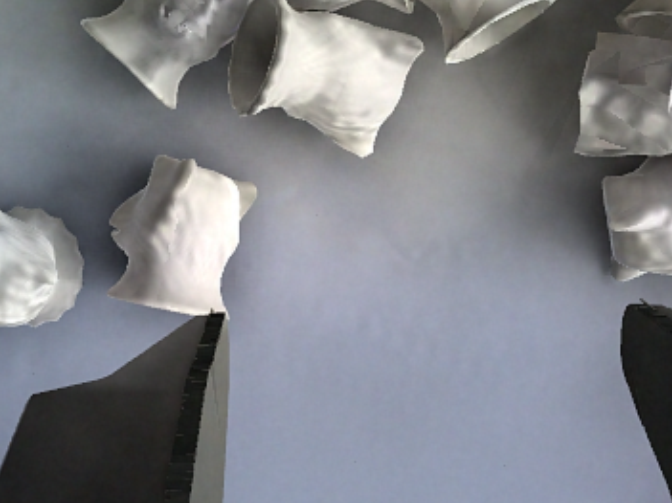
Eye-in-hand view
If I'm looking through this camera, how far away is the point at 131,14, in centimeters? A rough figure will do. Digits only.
26
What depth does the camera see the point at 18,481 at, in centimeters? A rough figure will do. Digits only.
9
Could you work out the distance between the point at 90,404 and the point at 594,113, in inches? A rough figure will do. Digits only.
7
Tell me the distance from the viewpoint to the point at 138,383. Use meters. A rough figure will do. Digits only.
0.10
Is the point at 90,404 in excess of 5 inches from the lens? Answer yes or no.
no
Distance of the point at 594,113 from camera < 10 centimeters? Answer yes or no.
no
